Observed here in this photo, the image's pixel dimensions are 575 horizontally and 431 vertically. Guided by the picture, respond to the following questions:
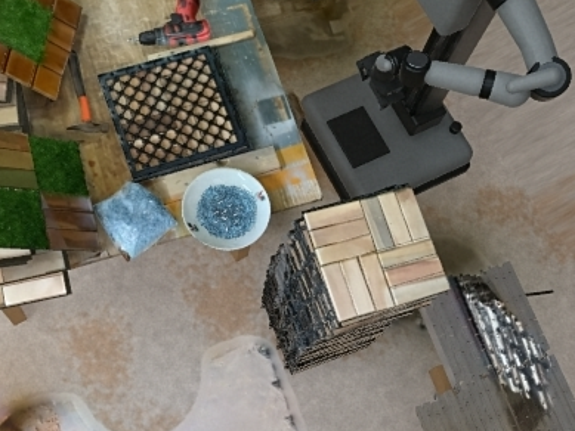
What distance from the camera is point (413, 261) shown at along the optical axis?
202.4cm

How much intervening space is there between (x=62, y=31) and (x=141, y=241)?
0.624 m

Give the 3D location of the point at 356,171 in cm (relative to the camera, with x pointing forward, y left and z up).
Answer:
(280.9, -23.8, 14.8)

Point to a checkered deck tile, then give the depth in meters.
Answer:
(28, 220), 1.852 meters

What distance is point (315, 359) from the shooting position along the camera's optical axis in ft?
8.509

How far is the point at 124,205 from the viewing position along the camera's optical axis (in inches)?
79.53

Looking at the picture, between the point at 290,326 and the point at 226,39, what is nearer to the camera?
the point at 226,39

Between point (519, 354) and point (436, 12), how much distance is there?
1.027 m

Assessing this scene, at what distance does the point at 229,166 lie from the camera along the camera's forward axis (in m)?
2.112

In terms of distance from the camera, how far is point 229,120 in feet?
7.079

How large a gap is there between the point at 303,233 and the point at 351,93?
39.56 inches

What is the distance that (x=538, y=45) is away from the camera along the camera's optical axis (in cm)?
179.4

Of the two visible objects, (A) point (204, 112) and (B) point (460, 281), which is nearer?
(A) point (204, 112)

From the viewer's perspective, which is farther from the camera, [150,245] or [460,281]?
[460,281]

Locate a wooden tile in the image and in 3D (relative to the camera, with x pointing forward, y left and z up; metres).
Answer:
[382, 270], at (2.004, -0.234, -0.138)

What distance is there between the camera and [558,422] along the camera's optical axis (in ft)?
7.792

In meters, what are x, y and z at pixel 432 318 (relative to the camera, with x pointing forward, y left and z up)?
(2.447, -0.440, -0.313)

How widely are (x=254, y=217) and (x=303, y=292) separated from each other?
0.267 meters

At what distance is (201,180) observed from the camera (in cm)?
206.3
